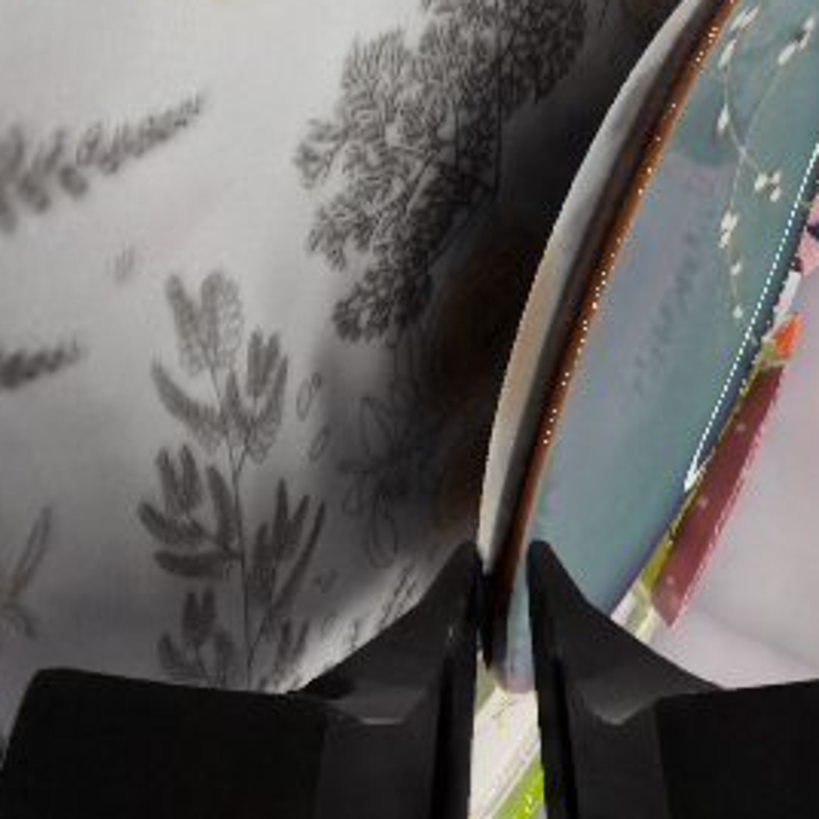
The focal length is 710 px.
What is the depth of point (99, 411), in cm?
6.8
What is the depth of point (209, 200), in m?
0.07
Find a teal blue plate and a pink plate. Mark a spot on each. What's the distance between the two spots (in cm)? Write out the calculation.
Teal blue plate: at (750, 53), depth: about 16.1 cm
Pink plate: at (734, 450), depth: about 36.5 cm
Gap in the image plane: about 13.1 cm
Depth gap = 36.5 - 16.1 = 20.4 cm
Total distance = sqrt(gap in the image plane^2 + depth gap^2) = sqrt(13.1^2 + 20.4^2) = 24.2 cm
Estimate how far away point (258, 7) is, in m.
0.06
